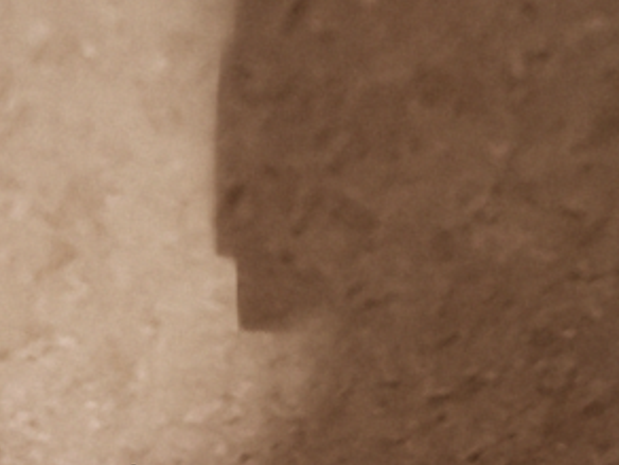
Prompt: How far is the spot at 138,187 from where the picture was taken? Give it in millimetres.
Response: 142 mm

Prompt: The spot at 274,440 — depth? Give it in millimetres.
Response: 174 mm

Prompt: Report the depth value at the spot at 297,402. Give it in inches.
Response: 6.7 in

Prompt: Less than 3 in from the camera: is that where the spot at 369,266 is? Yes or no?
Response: no

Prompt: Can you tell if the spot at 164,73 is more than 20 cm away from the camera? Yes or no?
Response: no

